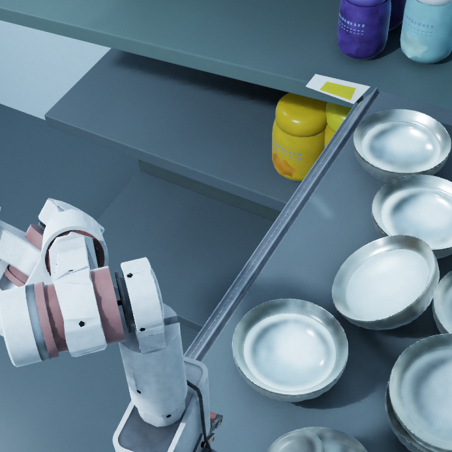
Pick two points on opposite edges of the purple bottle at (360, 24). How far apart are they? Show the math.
Physical size: about 7.9 cm
Endpoints: (337, 23), (388, 27)
Size in the image = sqrt((388 - 337)^2 + (27 - 23)^2) = 51 px
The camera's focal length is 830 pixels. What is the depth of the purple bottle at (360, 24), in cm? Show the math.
Distance = focal length * physical size / size in the image = 830 * 7.9 / 51 = 128.6 cm
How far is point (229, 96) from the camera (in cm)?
193.5
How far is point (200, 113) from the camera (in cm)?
190.5
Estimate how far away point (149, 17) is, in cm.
150.8
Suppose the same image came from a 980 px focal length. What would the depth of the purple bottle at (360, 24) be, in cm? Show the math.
Distance = focal length * physical size / size in the image = 980 * 7.9 / 51 = 151.8 cm
